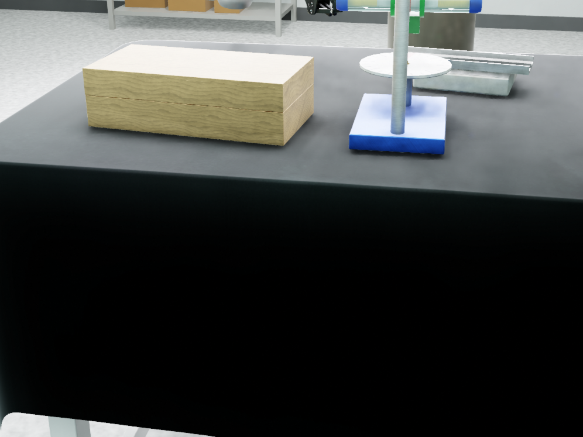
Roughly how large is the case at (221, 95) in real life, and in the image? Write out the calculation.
Actual span ≈ 28.3 cm
Edge pixels: (84, 86), (313, 102)
Apparent span = √((313 - 84)² + (102 - 86)²) = 230 px
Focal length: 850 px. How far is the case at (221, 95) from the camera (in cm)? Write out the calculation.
Depth = focal length × actual span / apparent span = 850 × 28.3 / 230 = 104.6 cm
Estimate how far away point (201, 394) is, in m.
1.009
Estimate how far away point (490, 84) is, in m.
1.157
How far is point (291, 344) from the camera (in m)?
0.961
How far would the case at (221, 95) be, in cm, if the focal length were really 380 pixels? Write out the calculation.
Depth = focal length × actual span / apparent span = 380 × 28.3 / 230 = 46.8 cm
